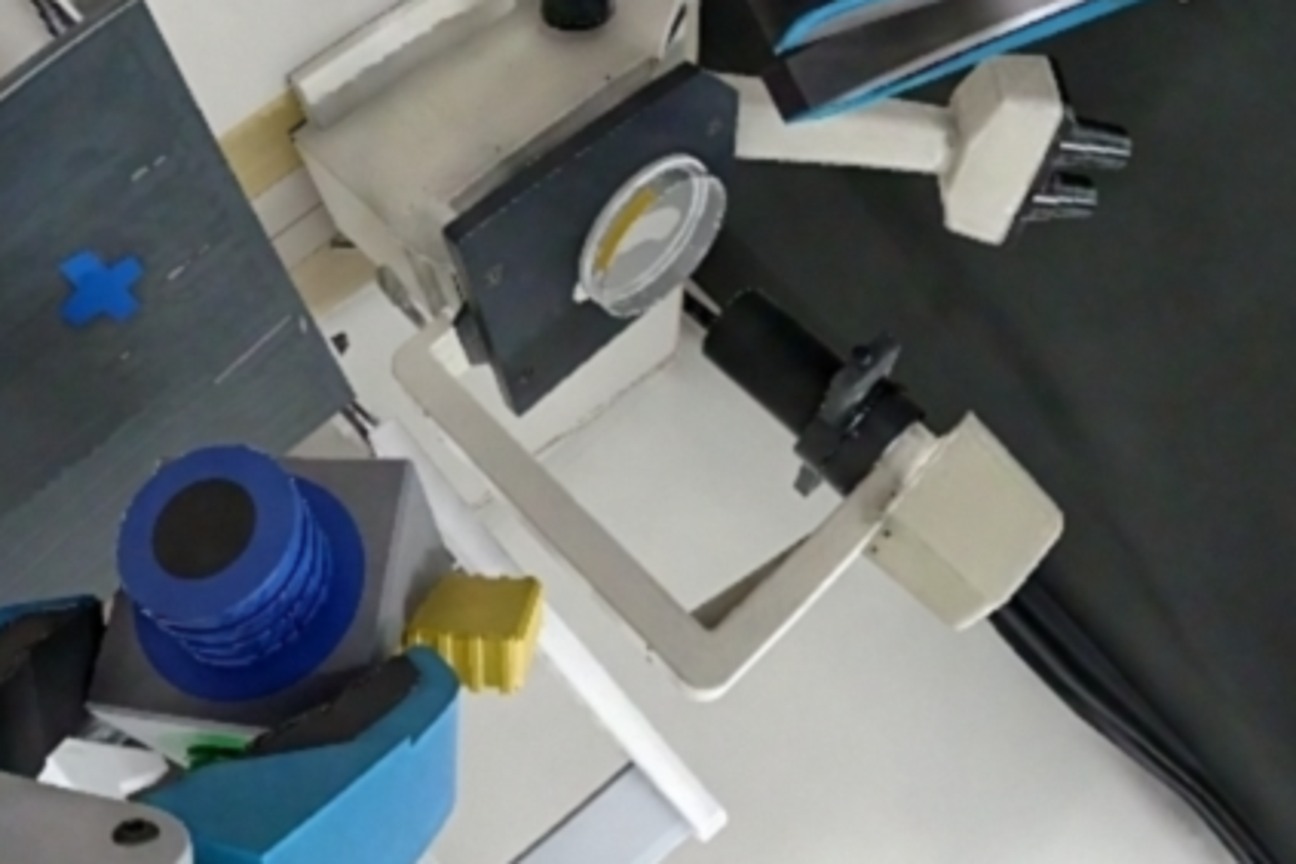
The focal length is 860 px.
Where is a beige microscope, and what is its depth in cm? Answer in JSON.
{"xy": [458, 200], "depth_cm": 43.3}
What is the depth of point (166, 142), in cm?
24.2
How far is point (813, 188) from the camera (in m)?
0.823
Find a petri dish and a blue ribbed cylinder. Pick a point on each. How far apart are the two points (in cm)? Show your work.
Petri dish: pixel (654, 261), depth ≈ 44.9 cm
Blue ribbed cylinder: pixel (200, 531), depth ≈ 16.5 cm
Difference across the image ≈ 18.5 cm
Depth difference = 44.9 - 16.5 = 28.4 cm
Total distance = √(difference across the image² + depth difference²) = √(18.5² + 28.4²) = 33.9 cm
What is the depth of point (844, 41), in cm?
27.2
